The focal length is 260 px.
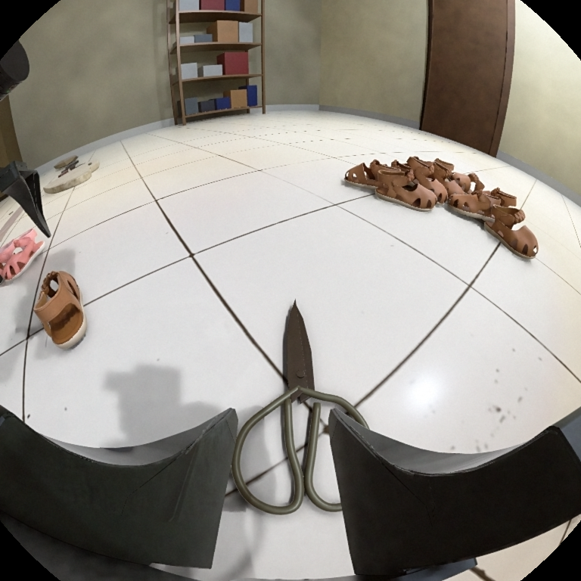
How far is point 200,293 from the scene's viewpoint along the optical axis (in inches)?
11.98

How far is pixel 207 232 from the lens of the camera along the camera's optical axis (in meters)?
0.414

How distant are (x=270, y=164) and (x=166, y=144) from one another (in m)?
0.952

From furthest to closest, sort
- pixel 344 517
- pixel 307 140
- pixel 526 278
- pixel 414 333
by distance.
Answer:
1. pixel 307 140
2. pixel 526 278
3. pixel 414 333
4. pixel 344 517

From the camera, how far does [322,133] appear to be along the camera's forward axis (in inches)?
49.84

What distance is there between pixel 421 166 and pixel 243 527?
2.283 feet

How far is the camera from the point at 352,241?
0.393 m

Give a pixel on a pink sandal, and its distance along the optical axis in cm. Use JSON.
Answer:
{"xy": [29, 250], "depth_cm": 35.2}

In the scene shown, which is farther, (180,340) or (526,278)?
(526,278)

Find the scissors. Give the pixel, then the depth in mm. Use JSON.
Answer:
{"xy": [299, 380], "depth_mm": 215}

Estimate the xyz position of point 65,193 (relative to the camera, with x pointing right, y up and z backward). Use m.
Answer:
(-0.986, 0.426, -0.752)

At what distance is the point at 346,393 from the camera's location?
21.3cm

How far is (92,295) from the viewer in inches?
11.79

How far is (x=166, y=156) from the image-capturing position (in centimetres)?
94.4

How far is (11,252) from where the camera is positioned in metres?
0.337

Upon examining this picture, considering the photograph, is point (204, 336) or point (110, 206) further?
point (110, 206)

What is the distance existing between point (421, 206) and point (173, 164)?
839 mm

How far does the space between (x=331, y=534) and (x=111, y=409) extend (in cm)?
22.1

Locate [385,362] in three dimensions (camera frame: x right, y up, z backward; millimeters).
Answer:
(94, -72, -235)
